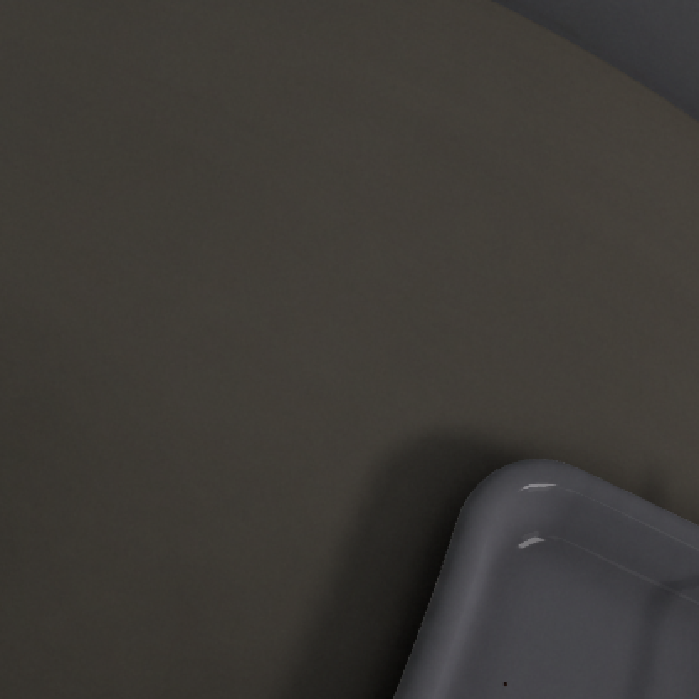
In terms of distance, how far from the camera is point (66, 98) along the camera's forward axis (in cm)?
24.1

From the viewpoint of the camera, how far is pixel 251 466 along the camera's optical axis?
17.2 cm

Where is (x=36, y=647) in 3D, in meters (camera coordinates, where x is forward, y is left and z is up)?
(0.136, 0.068, -0.067)

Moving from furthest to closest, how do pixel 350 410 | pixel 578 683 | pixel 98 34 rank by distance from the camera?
pixel 98 34
pixel 350 410
pixel 578 683

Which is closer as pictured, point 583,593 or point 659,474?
point 583,593

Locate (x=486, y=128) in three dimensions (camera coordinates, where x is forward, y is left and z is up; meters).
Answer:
(0.272, -0.058, 0.088)

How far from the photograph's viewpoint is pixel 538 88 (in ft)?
0.982

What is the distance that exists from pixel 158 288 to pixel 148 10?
0.166 metres

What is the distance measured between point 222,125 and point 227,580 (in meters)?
0.163

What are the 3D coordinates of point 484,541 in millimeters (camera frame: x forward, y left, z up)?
(157, -33, -43)

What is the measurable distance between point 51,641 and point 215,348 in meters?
0.089

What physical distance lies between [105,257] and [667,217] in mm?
216

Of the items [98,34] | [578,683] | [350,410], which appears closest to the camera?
[578,683]

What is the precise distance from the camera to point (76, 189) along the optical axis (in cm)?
21.5

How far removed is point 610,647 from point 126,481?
0.430 feet

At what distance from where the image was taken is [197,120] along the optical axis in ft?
0.799

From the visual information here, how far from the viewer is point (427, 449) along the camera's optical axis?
185 millimetres

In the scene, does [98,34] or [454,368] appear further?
[98,34]

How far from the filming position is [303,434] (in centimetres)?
18.0

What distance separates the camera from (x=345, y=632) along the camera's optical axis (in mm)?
154

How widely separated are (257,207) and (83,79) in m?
0.099

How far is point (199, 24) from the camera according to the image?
11.15 inches
